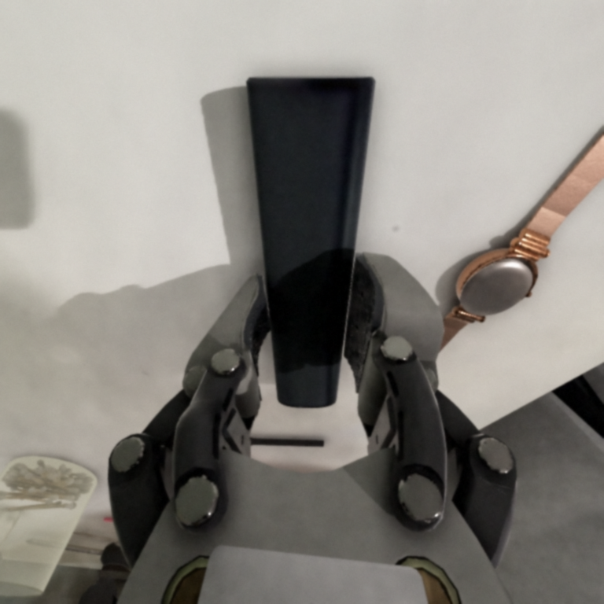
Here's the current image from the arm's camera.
Estimate the distance from the camera to the round grey disc at (493, 295). No need to be exact. Answer: 13cm
Is the spot at (367, 52) located more distant from the camera compared to the rose gold wristwatch at (525, 244)? Yes or no? Answer: no
Which is closer to where the photo was taken from, the spot at (195, 351) or the spot at (406, 213)? Answer: the spot at (195, 351)
How far is the long black bar at (300, 273) from where the picture was taken? No need to be exact. Answer: 11cm
